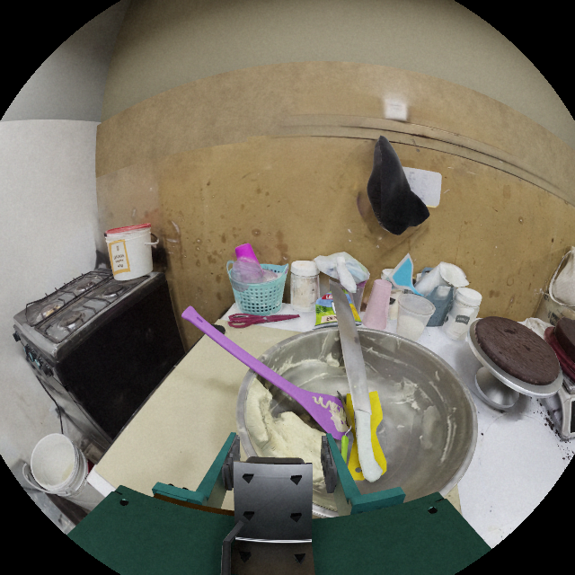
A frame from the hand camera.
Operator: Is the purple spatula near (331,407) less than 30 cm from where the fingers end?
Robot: Yes
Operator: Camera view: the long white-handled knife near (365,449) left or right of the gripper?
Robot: Right
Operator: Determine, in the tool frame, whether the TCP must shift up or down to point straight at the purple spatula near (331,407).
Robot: Down
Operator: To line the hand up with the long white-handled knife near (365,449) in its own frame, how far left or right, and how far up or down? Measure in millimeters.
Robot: 122 mm to the right; 111 mm down
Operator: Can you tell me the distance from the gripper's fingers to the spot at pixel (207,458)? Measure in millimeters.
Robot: About 241 mm
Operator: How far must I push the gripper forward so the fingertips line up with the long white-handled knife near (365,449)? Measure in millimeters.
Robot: About 135 mm
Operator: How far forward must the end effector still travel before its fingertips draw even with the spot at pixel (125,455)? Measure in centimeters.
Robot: About 11.5 cm
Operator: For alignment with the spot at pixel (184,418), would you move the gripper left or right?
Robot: Left
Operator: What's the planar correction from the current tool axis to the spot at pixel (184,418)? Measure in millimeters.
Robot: 188 mm to the left; 105 mm down
